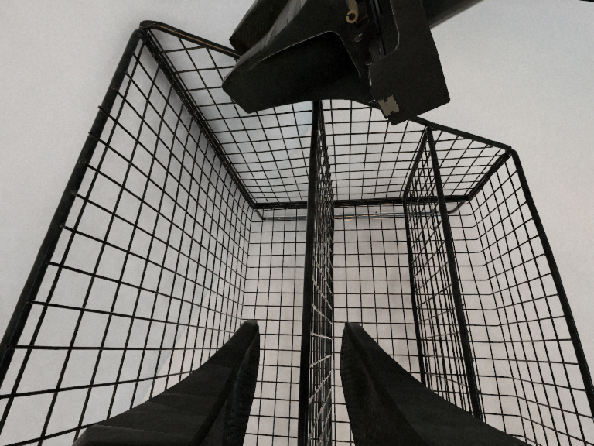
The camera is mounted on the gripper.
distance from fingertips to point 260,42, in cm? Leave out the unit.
12.8
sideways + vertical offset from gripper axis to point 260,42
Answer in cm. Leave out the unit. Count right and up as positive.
-1.8, 12.2
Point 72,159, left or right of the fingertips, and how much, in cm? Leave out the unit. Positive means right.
-11.7
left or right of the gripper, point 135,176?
left
